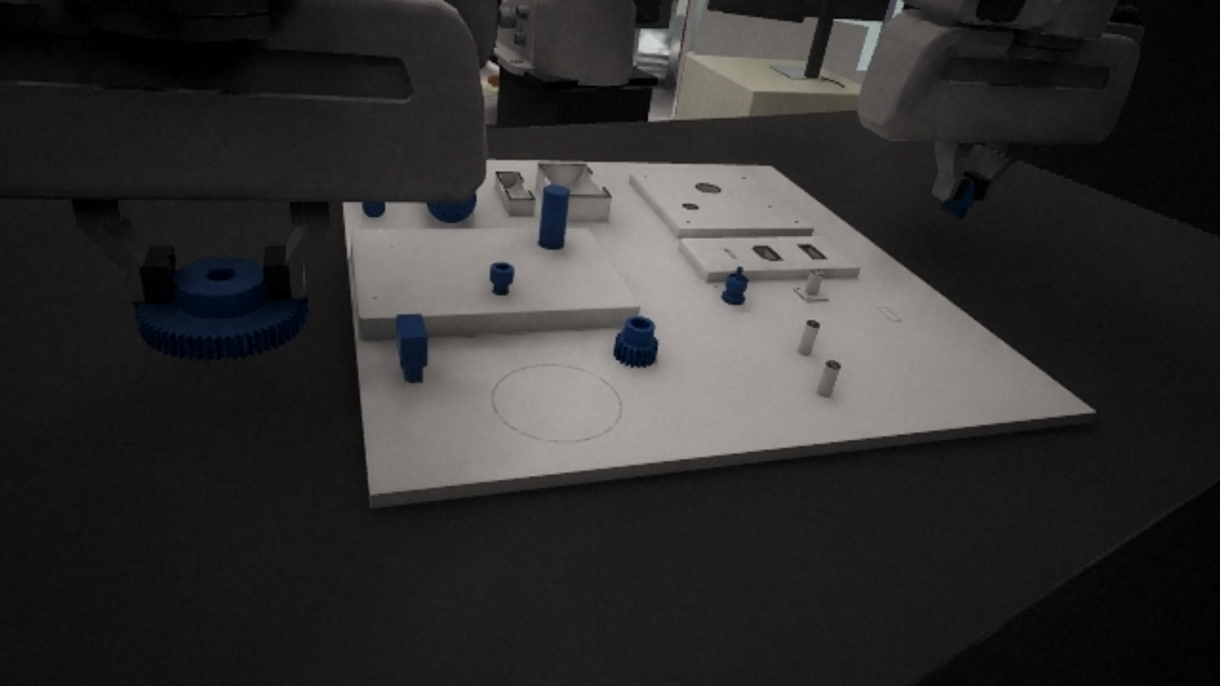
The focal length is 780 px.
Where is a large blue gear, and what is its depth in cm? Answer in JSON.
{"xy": [243, 319], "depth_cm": 30.4}
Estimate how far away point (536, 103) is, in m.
0.947
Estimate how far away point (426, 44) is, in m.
0.270
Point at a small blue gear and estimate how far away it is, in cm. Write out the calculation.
Location: (631, 338)
Endpoints: (632, 367), (642, 316)
Apparent size = sqrt((642 - 632)**2 + (367 - 316)**2) = 52 px
True size ~ 2.8 cm
Depth = focal length * true size / apparent size = 780 * 2.8 / 52 = 42.0 cm
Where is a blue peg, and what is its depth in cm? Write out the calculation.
Location: (553, 227)
Endpoints: (550, 249), (557, 185)
Apparent size = sqrt((557 - 550)**2 + (249 - 185)**2) = 64 px
True size ~ 3.9 cm
Depth = focal length * true size / apparent size = 780 * 3.9 / 64 = 47.5 cm
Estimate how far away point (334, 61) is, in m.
0.266
